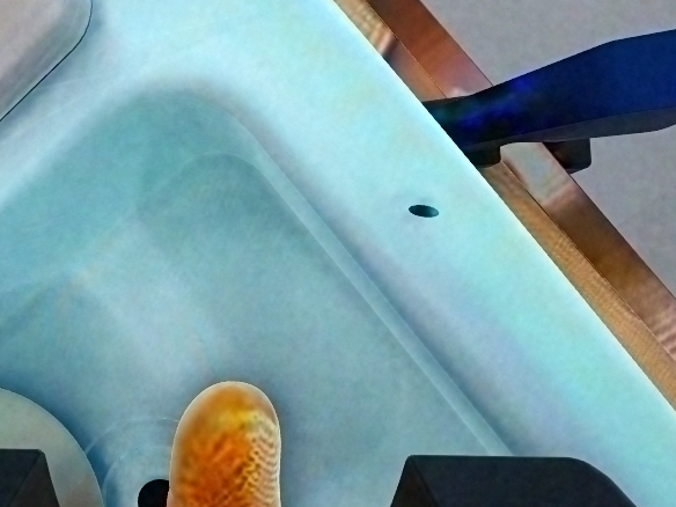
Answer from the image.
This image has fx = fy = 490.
* **camera depth of the orange brown bread roll at (214, 447):** 12 centimeters.
* **the point at (548, 200) camera distance:** 19 centimeters.
* **the point at (302, 256) distance from lens:** 15 centimeters.
